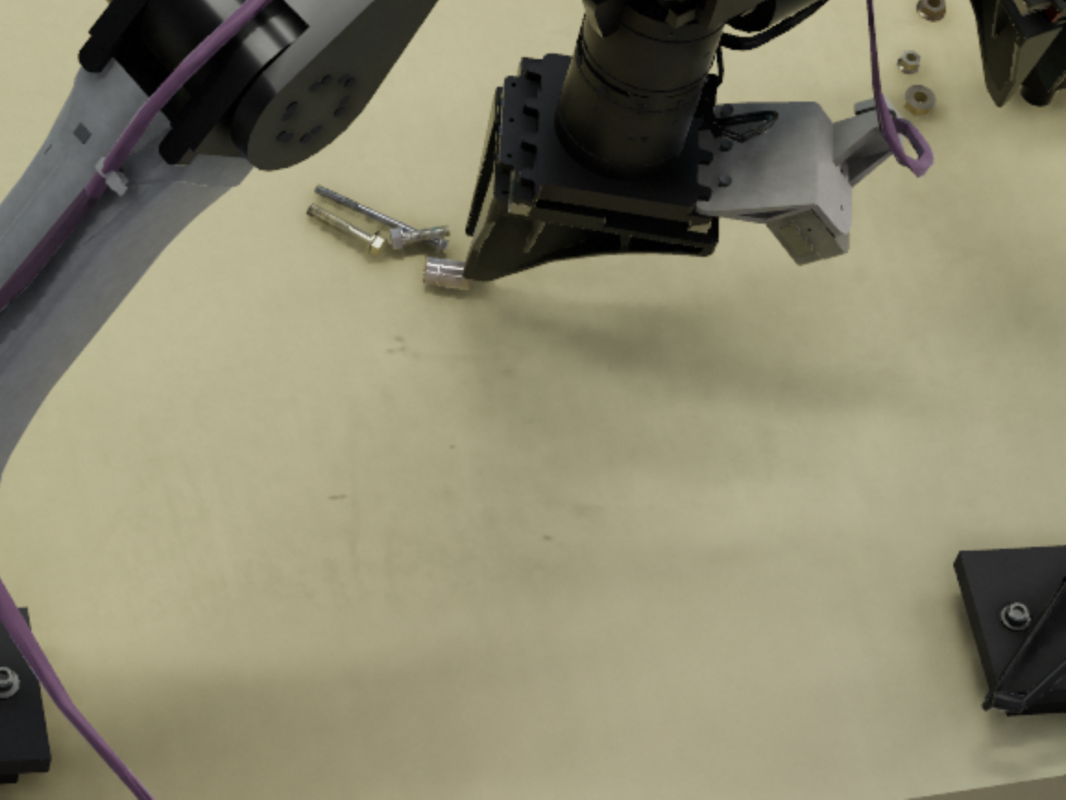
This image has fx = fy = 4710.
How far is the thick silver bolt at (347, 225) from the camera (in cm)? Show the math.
Actual size ≈ 4.0 cm
Endpoints: (312, 203), (383, 249)
Size in pixels = √((383 - 312)² + (249 - 203)²) = 85 px
Distance from the camera = focal length × actual size / size in pixels = 4710 × 4.0 / 85 = 221.6 cm
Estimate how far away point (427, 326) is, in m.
2.108
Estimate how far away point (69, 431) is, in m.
2.038
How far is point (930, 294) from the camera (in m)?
2.172
